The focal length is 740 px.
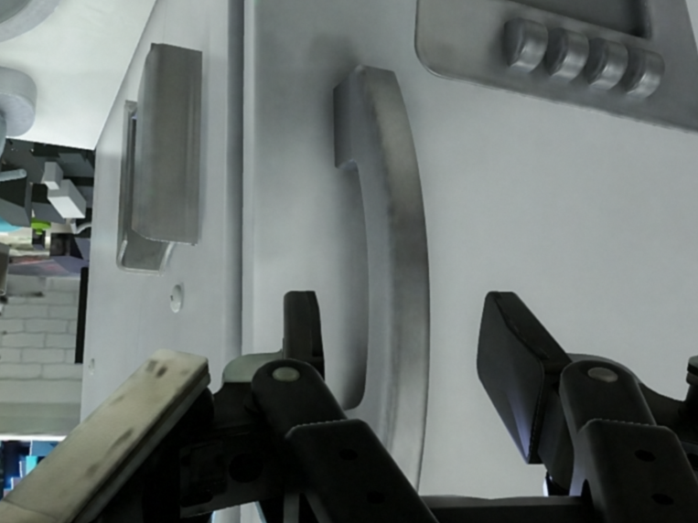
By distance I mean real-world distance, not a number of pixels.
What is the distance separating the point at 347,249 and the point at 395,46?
0.241ft

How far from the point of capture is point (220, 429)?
4.58 inches

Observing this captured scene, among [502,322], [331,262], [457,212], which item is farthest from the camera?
[457,212]

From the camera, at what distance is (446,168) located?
0.24m

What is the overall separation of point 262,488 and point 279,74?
0.14 meters

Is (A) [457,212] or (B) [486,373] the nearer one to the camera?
(B) [486,373]

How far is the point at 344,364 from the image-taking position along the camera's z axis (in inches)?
8.14

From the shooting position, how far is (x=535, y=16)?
277 millimetres

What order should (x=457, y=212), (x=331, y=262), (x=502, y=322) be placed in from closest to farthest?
(x=502, y=322) < (x=331, y=262) < (x=457, y=212)

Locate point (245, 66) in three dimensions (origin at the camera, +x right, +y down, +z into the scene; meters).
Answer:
(-0.032, -0.060, 0.224)

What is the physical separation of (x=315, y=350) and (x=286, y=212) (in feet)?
0.26

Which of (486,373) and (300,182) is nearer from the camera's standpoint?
(486,373)

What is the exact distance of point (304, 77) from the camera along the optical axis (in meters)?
0.22

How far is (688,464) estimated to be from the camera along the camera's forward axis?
9.9cm

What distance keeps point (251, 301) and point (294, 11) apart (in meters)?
0.09

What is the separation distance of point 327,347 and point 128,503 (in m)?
0.11

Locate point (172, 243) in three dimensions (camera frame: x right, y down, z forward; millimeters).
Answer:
(-64, -7, 261)

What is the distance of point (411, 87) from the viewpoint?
0.24 m

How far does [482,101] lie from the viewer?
256 millimetres

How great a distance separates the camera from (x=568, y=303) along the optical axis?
0.25 metres

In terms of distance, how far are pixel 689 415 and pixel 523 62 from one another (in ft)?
0.54

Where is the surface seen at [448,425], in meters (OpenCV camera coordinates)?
(0.029, 0.048, 0.218)
